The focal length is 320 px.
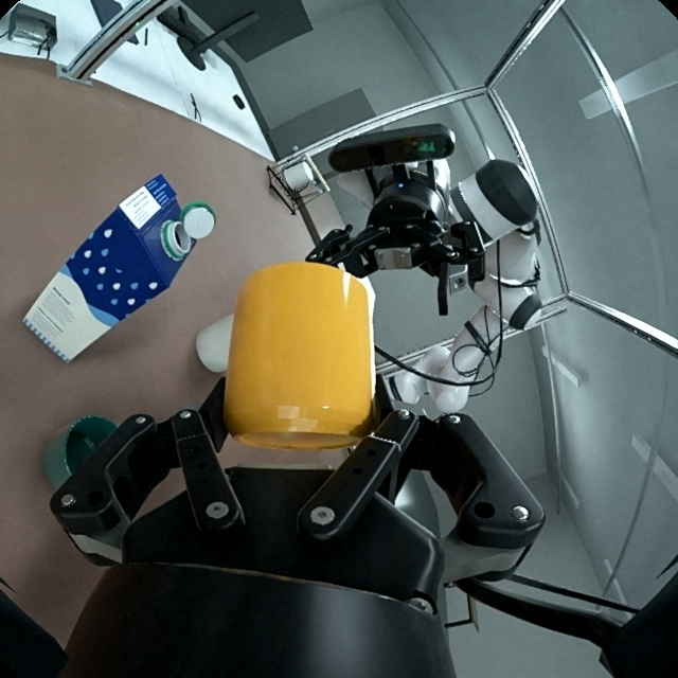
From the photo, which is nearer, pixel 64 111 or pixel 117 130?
pixel 64 111

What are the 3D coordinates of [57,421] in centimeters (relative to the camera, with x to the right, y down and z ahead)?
(-28.1, 8.2, 22.6)

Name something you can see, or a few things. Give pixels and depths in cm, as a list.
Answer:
- black wire rack (313, 165): 117.6 cm
- yellow mug (290, 393): 11.4 cm

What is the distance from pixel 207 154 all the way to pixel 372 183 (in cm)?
67.4

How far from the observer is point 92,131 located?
0.343m

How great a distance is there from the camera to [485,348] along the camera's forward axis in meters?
0.809

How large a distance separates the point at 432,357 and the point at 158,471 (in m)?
0.917

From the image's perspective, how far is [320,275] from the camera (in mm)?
138

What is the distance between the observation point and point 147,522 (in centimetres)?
6.4

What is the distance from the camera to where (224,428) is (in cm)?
13.7

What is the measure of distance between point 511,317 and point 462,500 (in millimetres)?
700

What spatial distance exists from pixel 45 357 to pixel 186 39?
1.379 meters

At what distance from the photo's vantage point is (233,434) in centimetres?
12.6

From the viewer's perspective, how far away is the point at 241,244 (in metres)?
0.772

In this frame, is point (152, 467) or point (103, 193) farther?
point (103, 193)

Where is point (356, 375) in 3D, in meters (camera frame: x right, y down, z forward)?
(0.007, 0.015, 0.128)

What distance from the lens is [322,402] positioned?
11.5cm

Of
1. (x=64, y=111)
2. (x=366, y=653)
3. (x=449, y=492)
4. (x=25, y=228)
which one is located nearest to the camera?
(x=366, y=653)
